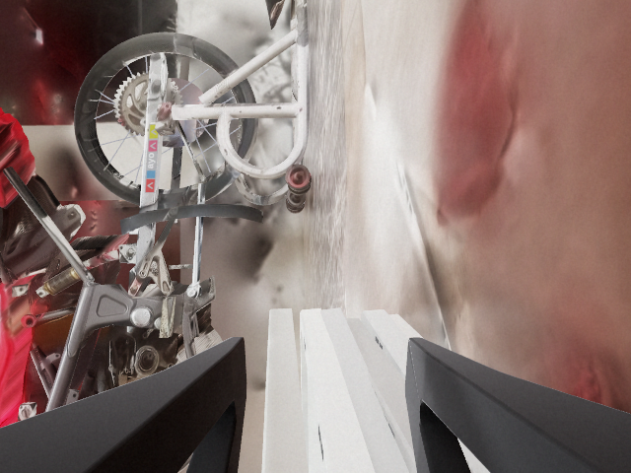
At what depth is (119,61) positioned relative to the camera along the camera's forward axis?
57.76 inches

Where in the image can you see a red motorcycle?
[45,333]

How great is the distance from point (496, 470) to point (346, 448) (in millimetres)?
134

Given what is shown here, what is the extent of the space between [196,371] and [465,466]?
5.1cm

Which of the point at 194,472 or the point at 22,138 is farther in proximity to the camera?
the point at 22,138

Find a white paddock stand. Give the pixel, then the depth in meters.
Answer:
(299, 44), 1.290 meters

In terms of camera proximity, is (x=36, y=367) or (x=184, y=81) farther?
(x=184, y=81)

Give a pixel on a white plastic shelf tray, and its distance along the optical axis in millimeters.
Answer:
(283, 382), 237 millimeters

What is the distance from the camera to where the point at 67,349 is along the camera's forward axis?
1.233m

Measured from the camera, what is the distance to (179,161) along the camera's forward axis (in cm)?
155.2

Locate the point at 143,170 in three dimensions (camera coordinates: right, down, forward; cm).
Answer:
(-44.6, -17.0, 130.1)

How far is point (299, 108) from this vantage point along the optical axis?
1.272 m

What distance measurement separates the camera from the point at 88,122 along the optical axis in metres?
1.445

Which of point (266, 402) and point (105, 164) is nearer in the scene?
point (266, 402)

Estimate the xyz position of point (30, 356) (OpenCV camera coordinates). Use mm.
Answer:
(-723, 304, 1273)

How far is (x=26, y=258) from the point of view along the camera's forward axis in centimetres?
134.2

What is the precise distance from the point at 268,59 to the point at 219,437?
4.262 ft

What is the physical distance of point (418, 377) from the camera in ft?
0.314

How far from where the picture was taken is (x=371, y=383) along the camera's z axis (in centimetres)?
23.8

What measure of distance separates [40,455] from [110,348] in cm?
140.3
